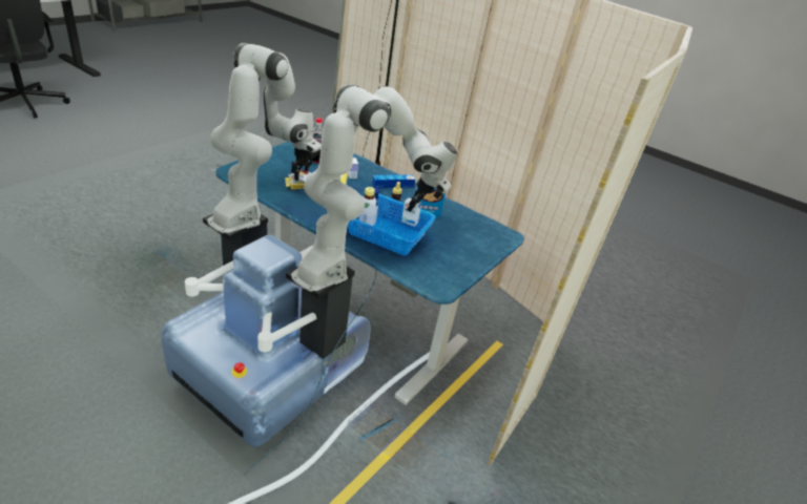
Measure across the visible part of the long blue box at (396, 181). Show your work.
Physical size ≈ 21.8 cm
Endpoints: (373, 181), (415, 181)
Size in the image = 415 - 373 = 42 px
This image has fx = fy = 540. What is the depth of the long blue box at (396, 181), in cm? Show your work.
Depth = focal length * physical size / size in the image = 540 * 21.8 / 42 = 280.3 cm
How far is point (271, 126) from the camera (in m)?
2.381
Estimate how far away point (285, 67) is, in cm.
202.6
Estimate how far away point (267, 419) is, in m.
2.118
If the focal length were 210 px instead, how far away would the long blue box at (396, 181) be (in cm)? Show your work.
Depth = focal length * physical size / size in the image = 210 * 21.8 / 42 = 109.0 cm
